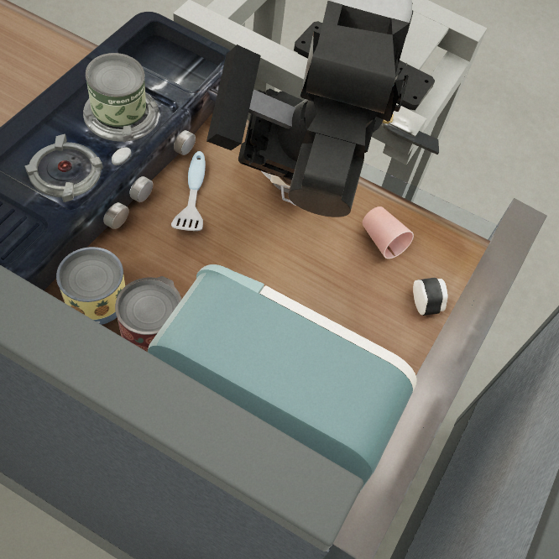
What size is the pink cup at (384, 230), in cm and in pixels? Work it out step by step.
Physical span ≈ 6.4 cm
Edge pixels: (366, 213), (404, 250)
Span in the image = √((404 − 366)² + (250 − 213)²) = 53 px
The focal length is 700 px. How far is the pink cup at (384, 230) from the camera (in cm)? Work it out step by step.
Distance from the camera = focal length × physical span ÷ span in the image = 700 × 6.4 ÷ 53 = 84.5 cm
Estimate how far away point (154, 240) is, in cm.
79.1
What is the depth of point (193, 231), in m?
0.806
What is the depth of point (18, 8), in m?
0.953
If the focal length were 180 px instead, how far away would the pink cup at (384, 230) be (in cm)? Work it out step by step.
Distance from the camera = focal length × physical span ÷ span in the image = 180 × 6.4 ÷ 53 = 21.7 cm
